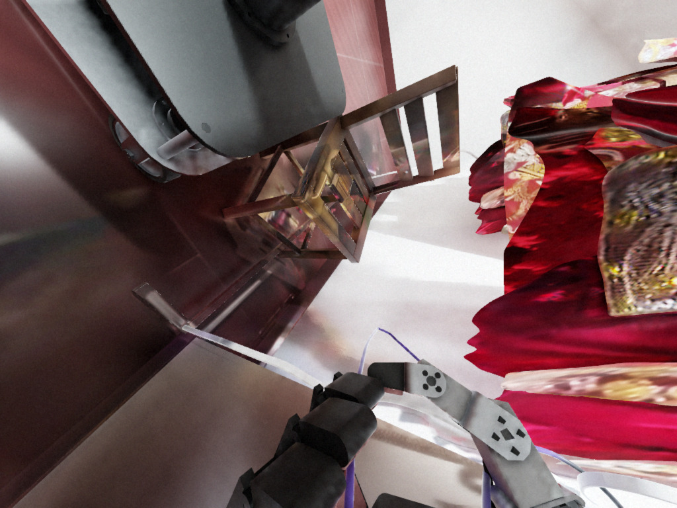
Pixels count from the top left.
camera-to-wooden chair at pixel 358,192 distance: 75 cm
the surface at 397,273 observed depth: 96 cm
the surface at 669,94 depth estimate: 24 cm
